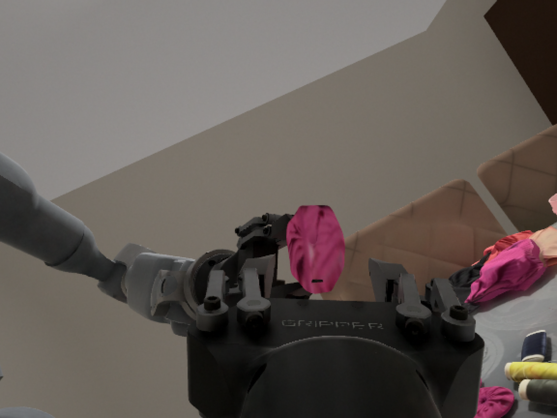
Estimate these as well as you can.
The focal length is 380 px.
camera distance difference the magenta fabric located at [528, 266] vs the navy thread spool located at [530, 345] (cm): 18
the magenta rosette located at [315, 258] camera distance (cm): 24
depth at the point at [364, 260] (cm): 82
